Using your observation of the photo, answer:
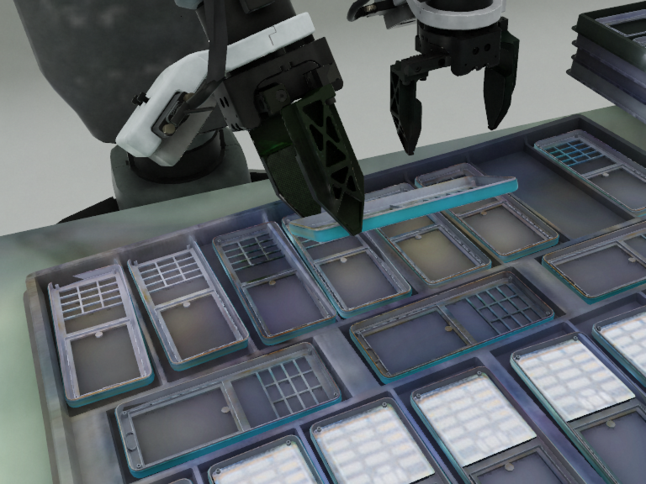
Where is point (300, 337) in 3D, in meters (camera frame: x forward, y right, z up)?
(0.497, -0.015, -0.063)

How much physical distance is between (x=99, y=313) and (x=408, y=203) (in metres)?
0.238

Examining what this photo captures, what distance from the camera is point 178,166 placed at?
706 mm

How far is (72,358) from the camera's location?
0.502 meters

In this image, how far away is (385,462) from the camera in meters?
0.418

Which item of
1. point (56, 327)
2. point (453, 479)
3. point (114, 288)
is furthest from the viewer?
point (114, 288)

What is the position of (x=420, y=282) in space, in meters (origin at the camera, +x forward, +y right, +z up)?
(0.535, 0.069, -0.029)

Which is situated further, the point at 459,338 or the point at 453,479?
the point at 459,338

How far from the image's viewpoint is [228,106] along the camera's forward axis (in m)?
0.401

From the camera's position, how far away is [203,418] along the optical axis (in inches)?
17.95

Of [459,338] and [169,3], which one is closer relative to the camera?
[459,338]

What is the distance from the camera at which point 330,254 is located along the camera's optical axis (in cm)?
58.2

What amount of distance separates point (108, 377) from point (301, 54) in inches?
9.74

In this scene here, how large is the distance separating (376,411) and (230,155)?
375 millimetres

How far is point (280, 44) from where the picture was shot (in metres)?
0.380

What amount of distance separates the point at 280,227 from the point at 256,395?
182 millimetres

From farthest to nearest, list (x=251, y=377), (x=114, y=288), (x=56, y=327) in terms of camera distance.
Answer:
1. (x=114, y=288)
2. (x=56, y=327)
3. (x=251, y=377)

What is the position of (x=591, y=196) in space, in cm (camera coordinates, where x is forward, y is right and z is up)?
(62.2, 22.3, 3.8)

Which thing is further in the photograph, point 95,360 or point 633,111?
point 633,111

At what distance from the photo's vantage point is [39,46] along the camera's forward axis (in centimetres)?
57.0

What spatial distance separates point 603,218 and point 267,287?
0.274 meters

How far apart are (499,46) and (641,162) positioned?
191mm

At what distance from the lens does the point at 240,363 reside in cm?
48.0
